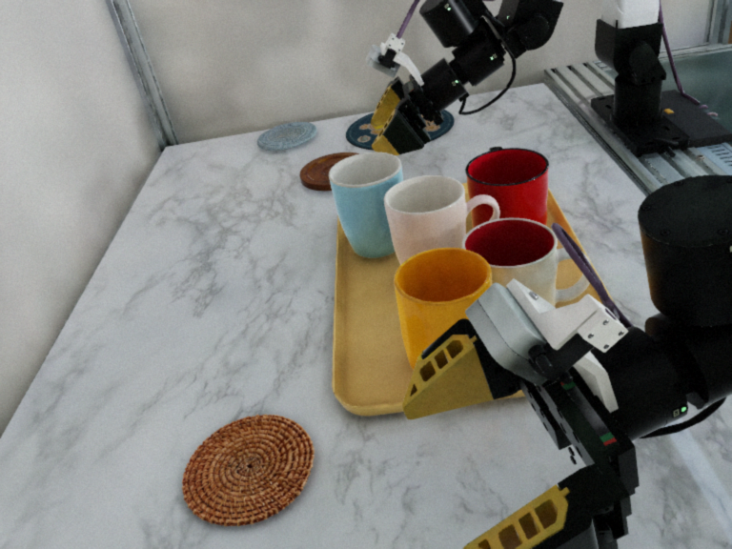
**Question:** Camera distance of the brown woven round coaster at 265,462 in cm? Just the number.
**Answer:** 52.2

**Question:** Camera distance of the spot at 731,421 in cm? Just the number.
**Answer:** 48.7

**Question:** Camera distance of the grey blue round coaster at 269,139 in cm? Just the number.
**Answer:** 110.4

